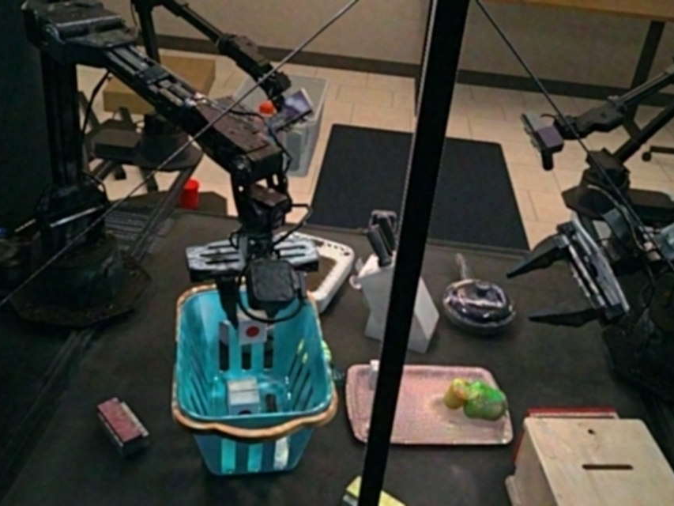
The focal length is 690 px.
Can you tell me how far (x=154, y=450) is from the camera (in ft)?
2.852

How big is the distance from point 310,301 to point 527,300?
46.5 cm

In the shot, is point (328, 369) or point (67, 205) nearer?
point (328, 369)

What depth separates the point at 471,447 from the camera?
3.002 ft

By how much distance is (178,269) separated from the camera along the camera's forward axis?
3.962 ft

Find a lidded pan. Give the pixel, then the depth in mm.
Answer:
[477,309], 1106 mm

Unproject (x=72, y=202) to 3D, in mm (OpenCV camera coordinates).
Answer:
(-383, -74, 1008)

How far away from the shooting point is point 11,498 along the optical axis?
795 millimetres

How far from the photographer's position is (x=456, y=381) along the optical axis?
0.944 m

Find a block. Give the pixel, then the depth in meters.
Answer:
[111,422], 0.861 meters

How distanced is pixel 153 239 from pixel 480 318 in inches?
23.96

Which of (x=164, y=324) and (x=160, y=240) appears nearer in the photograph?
(x=164, y=324)

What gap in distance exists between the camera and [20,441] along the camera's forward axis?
0.859m

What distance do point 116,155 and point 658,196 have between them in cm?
118.6

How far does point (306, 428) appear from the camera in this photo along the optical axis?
0.762m

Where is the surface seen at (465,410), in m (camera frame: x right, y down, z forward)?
(0.175, 0.215, 0.941)

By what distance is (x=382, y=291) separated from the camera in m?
1.045

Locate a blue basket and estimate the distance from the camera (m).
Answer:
(195, 307), 0.932 m

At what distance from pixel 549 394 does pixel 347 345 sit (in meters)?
0.310

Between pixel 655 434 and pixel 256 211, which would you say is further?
pixel 655 434
